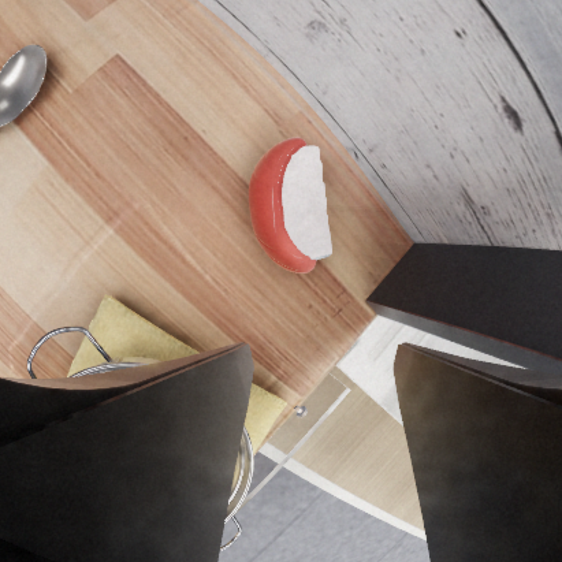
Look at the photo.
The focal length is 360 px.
Is the spoon at pixel (22, 90) still farther away than 40 mm along the line the tool tip is pointing? Format: JSON
Answer: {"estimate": true}
Is the white cabinet door at pixel (335, 492) still farther away than 98 mm along the line the tool tip is pointing? Format: JSON
Answer: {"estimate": false}
Is the point at (324, 163) still farther away than 200 mm along the line the tool tip is pointing? Format: JSON
Answer: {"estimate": false}
Is the point at (369, 229) still farther away than 40 mm along the line the tool tip is pointing? Format: JSON
Answer: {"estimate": true}
Is the point at (259, 123) still farther away than 200 mm along the line the tool tip is pointing? Format: JSON
Answer: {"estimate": false}
